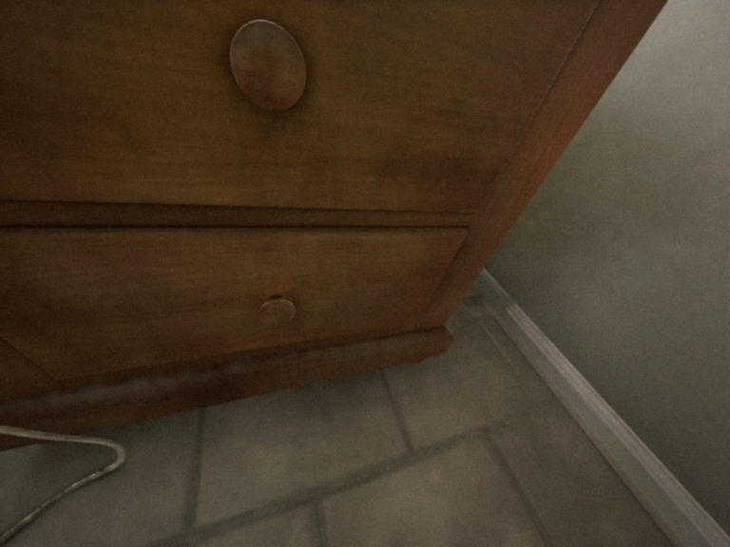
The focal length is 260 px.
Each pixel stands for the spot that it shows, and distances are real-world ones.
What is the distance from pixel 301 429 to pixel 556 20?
52.6 cm

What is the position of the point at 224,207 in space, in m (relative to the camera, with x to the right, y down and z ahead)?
(-0.109, -0.051, 0.198)

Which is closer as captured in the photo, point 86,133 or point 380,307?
point 86,133

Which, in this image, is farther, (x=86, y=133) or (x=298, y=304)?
(x=298, y=304)

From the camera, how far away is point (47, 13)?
0.112 m

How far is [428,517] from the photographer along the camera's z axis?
35.4 centimetres

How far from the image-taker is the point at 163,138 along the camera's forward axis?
0.153 metres

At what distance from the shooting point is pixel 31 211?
0.162 meters

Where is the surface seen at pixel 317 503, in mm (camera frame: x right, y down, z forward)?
(-63, 307, 340)

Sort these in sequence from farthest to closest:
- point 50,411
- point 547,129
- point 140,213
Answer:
point 50,411 → point 547,129 → point 140,213

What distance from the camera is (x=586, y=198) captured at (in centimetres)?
50.7

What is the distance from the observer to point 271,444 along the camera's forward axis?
1.235 ft

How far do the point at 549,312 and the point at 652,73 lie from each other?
0.451 meters

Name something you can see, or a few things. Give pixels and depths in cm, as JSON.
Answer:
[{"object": "brown wooden furniture", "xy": [189, 284], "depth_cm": 23.1}, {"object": "iron cord", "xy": [19, 432], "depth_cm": 19.2}]

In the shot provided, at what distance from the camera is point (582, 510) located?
39.7cm

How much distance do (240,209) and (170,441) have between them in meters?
0.366

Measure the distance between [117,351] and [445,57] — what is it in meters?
0.389

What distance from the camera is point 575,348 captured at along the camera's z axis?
0.540 metres
